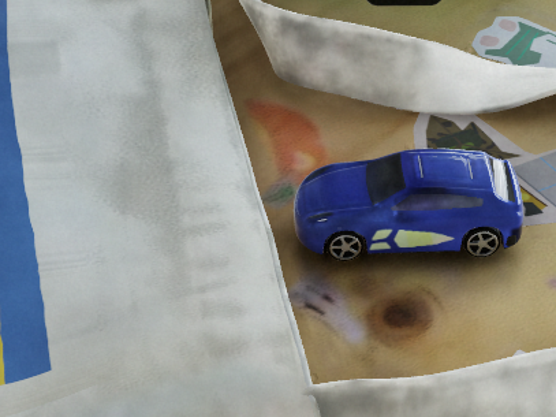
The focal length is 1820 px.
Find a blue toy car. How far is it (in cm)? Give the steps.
Location: (372, 205)
Endpoints: (293, 206), (521, 202)
Apparent size = √((521 - 293)² + (206 - 202)²) = 228 px
Physical size ≈ 6.9 cm
Distance = focal length · physical size / apparent size = 1820 · 6.9 / 228 = 55.1 cm
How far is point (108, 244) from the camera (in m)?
0.55
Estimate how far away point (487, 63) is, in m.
0.62
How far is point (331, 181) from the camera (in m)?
0.55
